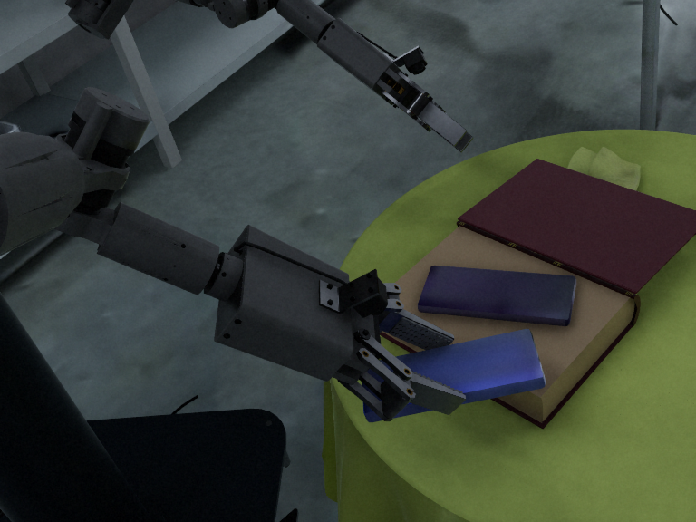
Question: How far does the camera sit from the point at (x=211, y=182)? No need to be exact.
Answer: 8 feet.

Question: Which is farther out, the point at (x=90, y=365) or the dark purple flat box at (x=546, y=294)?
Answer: The point at (x=90, y=365).

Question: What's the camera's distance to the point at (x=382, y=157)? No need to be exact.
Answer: 8 feet.

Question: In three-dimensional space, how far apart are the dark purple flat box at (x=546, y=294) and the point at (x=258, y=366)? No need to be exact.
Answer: 4 feet.

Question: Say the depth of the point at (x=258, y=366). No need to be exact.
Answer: 6 feet.

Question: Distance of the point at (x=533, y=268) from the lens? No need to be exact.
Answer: 3 feet.

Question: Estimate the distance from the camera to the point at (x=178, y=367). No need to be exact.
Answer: 6 feet.

